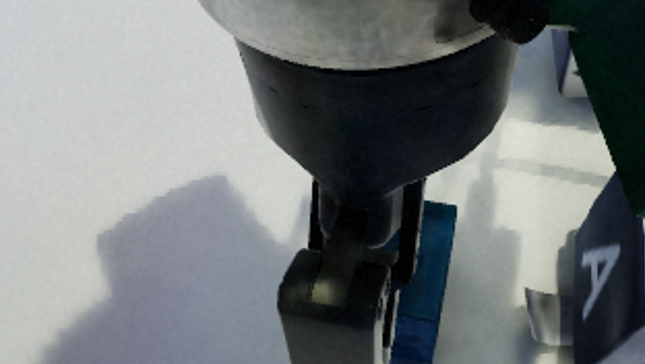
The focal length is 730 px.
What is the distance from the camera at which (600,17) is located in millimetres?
146

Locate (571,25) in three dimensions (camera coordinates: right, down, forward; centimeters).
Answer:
(5.0, -3.1, 14.8)

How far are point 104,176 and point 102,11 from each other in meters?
0.128

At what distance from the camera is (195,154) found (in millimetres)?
402

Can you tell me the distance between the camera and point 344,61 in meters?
0.142

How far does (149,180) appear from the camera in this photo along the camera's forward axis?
1.295 ft

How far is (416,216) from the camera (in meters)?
0.224

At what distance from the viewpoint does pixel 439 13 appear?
133mm

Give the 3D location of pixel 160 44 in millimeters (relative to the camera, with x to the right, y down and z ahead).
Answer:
(-100, -84, 447)

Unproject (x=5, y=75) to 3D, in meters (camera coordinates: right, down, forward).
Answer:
(-0.194, -0.065, 0.444)

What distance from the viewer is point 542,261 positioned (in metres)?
0.351

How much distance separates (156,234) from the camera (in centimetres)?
37.7

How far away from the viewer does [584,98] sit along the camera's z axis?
0.400 meters

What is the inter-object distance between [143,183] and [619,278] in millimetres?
243

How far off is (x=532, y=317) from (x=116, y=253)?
20.7cm
